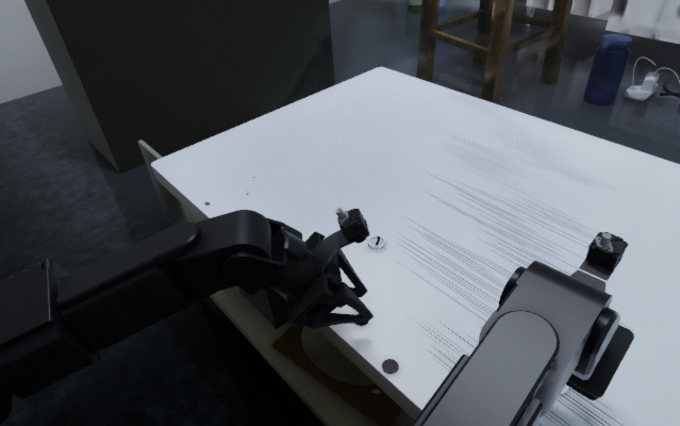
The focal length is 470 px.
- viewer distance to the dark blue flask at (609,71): 188.7 cm
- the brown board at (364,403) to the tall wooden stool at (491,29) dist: 147.8 cm
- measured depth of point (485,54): 185.0 cm
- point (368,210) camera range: 79.5 cm
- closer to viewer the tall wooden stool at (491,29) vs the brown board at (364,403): the brown board
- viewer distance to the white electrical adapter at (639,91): 198.4 cm
